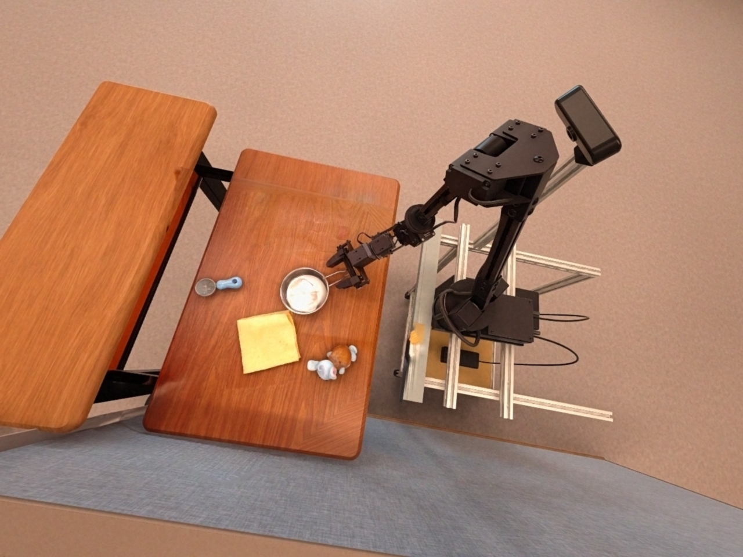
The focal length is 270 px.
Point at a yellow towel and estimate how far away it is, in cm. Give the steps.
Location: (274, 346)
Endpoints: (240, 346), (296, 336)
Span in the image = sqrt((296 - 240)**2 + (346 - 336)**2) = 57 px
Physical span ~ 10.7 cm
Depth = focal length * physical span / span in the image = 270 * 10.7 / 57 = 50.7 cm
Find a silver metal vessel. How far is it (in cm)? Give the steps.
Location: (298, 289)
Endpoints: (313, 312), (315, 269)
Span in the image = sqrt((315 - 313)**2 + (312 - 269)**2) = 43 px
Physical span ~ 9.2 cm
Depth = focal length * physical span / span in the image = 270 * 9.2 / 43 = 57.8 cm
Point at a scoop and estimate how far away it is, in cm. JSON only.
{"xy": [201, 289], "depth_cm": 54.8}
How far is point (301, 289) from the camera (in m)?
0.58
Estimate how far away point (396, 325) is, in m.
1.22
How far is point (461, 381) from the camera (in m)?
1.03
